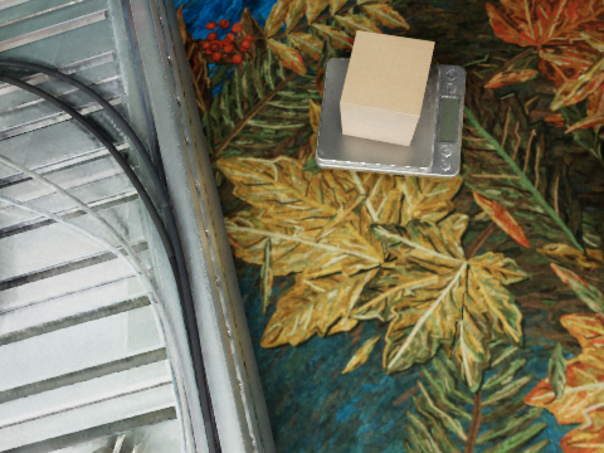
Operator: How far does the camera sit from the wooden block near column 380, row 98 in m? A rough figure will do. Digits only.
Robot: 0.29
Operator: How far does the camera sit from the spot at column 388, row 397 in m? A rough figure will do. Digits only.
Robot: 0.33
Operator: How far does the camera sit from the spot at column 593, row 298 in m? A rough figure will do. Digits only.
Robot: 0.32
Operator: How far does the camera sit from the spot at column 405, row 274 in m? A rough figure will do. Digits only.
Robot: 0.34
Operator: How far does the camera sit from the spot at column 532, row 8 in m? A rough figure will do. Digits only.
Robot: 0.37
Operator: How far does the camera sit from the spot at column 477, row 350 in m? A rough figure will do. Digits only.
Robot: 0.32
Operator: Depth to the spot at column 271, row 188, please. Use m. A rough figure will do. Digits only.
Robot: 0.37
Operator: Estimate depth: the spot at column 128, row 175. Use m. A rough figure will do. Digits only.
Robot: 0.30
